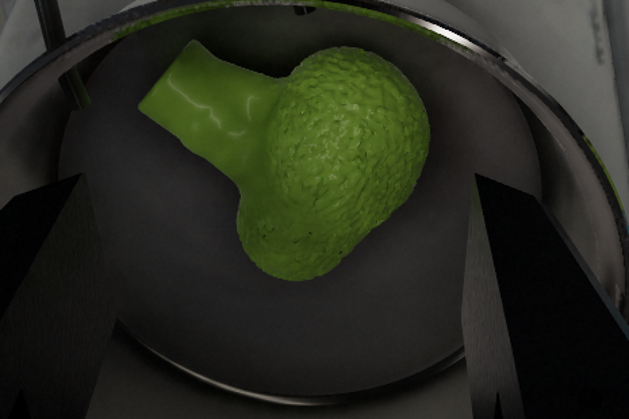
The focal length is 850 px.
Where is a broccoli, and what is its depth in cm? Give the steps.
Location: (372, 135)
Endpoints: (230, 178), (388, 61)
Size in the image = sqrt((388 - 230)^2 + (178 - 61)^2) = 197 px
Physical size ≈ 2.9 cm
Depth = focal length * physical size / size in the image = 850 * 2.9 / 197 = 12.5 cm
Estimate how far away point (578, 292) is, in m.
0.086
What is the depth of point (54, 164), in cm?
14.3
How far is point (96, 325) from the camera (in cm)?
11.1
